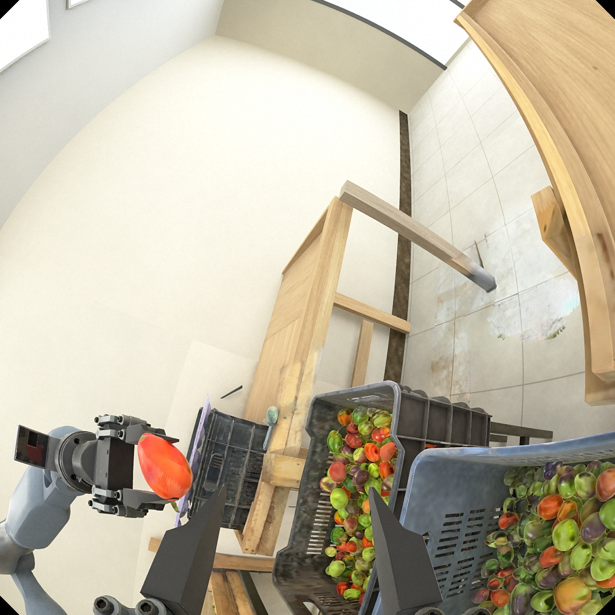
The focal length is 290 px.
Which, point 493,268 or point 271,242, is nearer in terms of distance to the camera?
point 493,268

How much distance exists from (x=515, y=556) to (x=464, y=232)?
1.766 metres

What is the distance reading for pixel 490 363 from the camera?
3.856 ft

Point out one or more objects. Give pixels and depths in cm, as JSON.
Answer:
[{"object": "red pepper", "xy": [156, 453], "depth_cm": 13.8}]

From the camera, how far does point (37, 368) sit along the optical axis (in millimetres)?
1034

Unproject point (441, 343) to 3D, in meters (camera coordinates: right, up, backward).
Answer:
(0.783, -0.209, -1.563)

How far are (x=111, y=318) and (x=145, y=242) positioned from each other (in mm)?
485

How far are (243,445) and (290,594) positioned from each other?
476 mm

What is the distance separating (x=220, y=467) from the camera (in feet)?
4.011

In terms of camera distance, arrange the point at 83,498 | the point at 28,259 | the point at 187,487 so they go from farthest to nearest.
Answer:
the point at 28,259
the point at 83,498
the point at 187,487

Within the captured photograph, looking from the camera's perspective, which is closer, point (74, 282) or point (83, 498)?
point (83, 498)

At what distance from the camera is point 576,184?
0.200 m

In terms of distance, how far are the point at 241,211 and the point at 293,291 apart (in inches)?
30.47

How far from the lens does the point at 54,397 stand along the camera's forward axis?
1.036 meters

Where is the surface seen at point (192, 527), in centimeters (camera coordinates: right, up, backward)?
(-3.8, -7.3, -7.2)

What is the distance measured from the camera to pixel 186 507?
2.150ft

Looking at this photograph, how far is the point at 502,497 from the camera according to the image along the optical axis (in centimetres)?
38.9

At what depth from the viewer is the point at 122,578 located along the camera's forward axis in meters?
0.819
